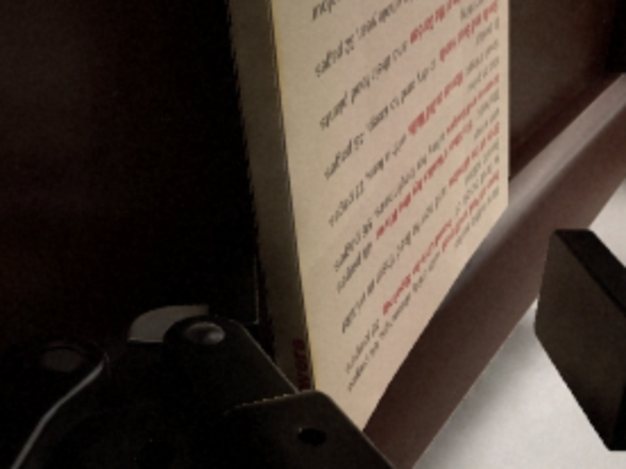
How far into the scene is the spot at pixel 540,32, counting from the camera (cm)? Digits only. 33.9
Could you work out the distance between the spot at pixel 540,32 and the spot at pixel 477,254 (cm)? Digits only. 10.8
Which would the camera see as farther away: the spot at pixel 375,121 or the spot at pixel 477,254? spot at pixel 477,254
Can you measure the spot at pixel 436,456 to the spot at pixel 375,121 (cm)? Digits only. 26.2
distance the spot at pixel 531,7 and the spot at pixel 486,361
Answer in cm. Digits only. 13.0
Tell me the distance from the camera to the spot at pixel 531,7. Answer in cm. Digits only. 32.1
